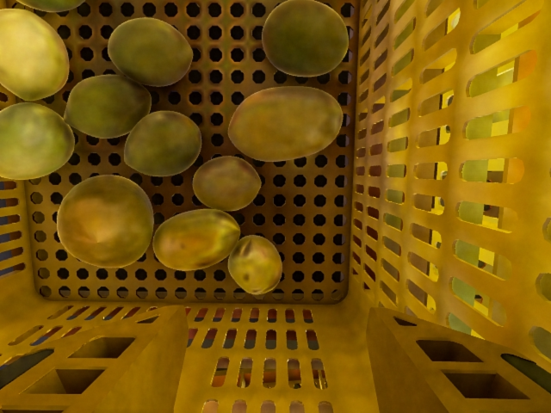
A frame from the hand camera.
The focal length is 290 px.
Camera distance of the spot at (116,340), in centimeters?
Approximately 7.1 centimeters.

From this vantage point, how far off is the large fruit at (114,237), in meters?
The large fruit at (114,237) sits about 0.207 meters away.

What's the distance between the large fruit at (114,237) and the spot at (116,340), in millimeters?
Close to 157 millimeters.

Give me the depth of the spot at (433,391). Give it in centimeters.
About 5.1 centimeters.

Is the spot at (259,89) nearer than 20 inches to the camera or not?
Yes

